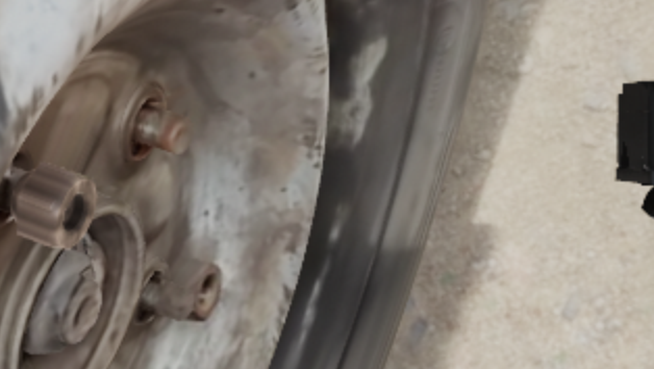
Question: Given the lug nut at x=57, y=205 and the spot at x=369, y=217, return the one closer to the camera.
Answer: The lug nut at x=57, y=205.

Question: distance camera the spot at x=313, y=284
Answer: 0.532 meters.

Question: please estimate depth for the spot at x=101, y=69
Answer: 0.327 meters.

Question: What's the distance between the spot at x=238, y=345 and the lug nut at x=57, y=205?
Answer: 0.168 meters.

